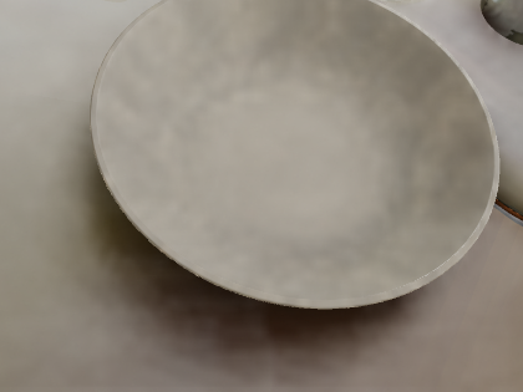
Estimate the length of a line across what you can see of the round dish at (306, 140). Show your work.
Actual span: about 13.4 cm
Opposite edges: (96, 75), (492, 208)
Span in pixels = sqrt((492 - 96)^2 + (208 - 75)^2) = 418 px
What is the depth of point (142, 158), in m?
0.156
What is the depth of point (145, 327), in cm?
14.8
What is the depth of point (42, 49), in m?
0.199
